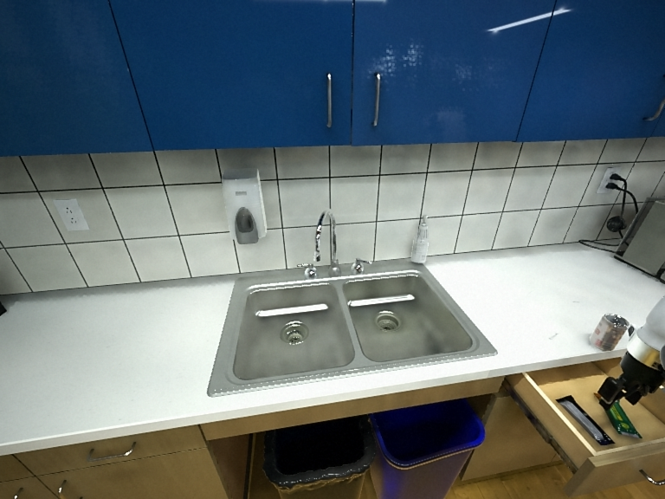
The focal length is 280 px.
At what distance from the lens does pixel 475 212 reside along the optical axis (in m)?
1.276

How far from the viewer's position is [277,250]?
1209 millimetres

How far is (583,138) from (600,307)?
63.4 centimetres

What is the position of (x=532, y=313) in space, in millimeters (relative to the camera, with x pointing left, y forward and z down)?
(-711, 991, 226)

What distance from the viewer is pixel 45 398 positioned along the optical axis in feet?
2.375

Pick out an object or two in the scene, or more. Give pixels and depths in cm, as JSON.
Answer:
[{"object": "drink can", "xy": [607, 328], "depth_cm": 81.1}, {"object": "black snack bar", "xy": [577, 415], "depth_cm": 80.6}, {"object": "faucet spout", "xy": [332, 220], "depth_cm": 107.8}]

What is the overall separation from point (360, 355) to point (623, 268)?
1.290 m

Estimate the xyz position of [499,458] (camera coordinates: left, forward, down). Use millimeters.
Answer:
(-686, 1150, 861)

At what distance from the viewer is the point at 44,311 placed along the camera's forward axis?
102.5cm

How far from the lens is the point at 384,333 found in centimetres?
108.9

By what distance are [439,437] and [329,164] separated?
128.5 centimetres

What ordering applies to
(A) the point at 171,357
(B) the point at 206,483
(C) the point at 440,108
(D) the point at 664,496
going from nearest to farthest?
1. (C) the point at 440,108
2. (A) the point at 171,357
3. (B) the point at 206,483
4. (D) the point at 664,496

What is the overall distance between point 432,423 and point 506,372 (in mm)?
641

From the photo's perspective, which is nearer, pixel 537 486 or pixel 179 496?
pixel 179 496

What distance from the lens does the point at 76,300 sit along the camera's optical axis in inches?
42.54

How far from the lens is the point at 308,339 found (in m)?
1.065

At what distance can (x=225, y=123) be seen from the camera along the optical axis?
2.062 feet
